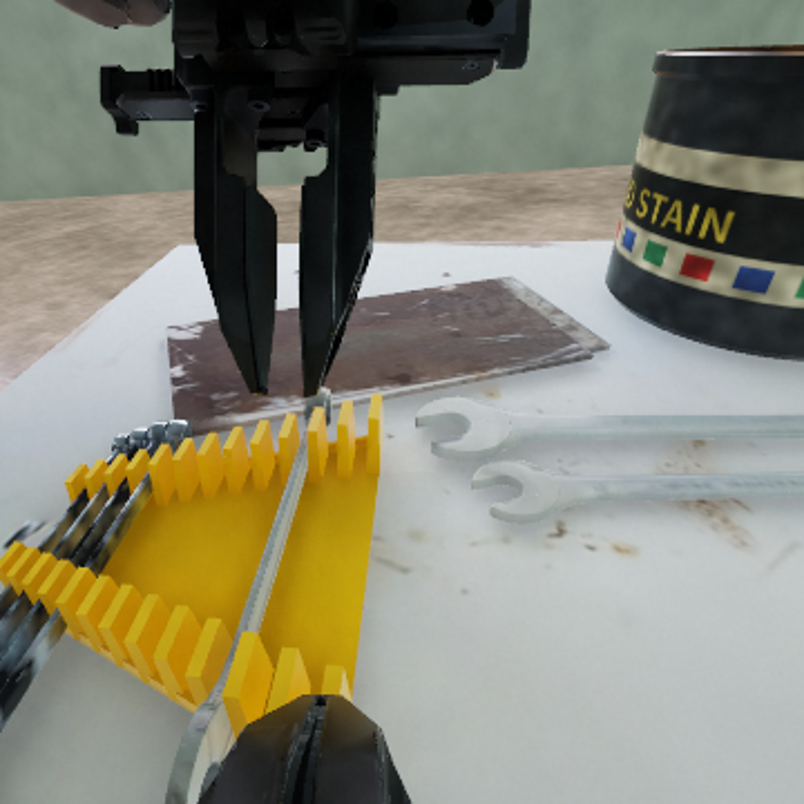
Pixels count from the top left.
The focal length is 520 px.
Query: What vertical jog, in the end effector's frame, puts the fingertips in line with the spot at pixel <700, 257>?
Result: 10.4 centimetres up
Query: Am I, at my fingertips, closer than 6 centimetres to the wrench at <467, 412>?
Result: Nope
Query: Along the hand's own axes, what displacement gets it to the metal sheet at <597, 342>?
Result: 12.4 centimetres to the right, 6.5 centimetres up, 17.8 centimetres forward
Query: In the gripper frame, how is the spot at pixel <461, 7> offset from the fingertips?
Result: 2.8 centimetres to the right, 13.2 centimetres up, 3.5 centimetres forward
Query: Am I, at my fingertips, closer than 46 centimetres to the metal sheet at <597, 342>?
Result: Yep
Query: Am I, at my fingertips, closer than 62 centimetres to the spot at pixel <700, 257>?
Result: Yep
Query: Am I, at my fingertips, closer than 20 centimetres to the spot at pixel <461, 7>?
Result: Yep
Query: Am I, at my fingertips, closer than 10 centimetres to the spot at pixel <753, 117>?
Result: Nope
